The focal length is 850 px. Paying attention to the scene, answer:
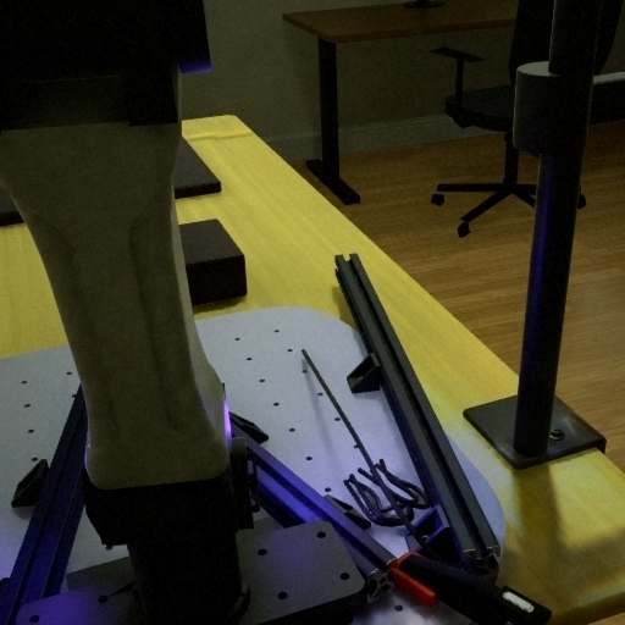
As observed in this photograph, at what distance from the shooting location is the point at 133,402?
1.166 feet

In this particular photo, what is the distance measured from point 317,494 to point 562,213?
9.96 inches

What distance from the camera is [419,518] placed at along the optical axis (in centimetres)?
60.3

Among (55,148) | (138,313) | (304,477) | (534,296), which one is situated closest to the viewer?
(55,148)

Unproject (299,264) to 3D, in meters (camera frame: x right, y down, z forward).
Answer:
(-0.015, -0.057, 1.002)

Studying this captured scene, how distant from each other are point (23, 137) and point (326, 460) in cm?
44.5

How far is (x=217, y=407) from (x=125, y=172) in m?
0.157

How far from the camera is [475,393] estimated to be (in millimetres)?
756

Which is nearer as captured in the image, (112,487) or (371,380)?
(112,487)

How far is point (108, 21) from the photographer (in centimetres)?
23.8

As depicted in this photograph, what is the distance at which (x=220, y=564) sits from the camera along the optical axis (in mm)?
468

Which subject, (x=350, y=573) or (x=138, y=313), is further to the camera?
(x=350, y=573)

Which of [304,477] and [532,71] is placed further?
[304,477]

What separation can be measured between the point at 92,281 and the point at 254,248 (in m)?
0.742

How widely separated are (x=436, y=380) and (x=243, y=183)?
0.578m

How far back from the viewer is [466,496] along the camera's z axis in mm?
583

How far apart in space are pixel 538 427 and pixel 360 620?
21.6 centimetres

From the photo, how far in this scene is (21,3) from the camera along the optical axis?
232 mm

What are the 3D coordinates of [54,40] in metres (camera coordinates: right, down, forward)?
(-0.073, -0.077, 0.241)

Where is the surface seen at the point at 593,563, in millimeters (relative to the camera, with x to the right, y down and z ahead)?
(190, 169, 574)

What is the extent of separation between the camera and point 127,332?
1.073 feet

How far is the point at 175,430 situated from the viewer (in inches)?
14.63

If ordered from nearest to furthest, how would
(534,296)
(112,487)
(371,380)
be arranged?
(112,487), (534,296), (371,380)
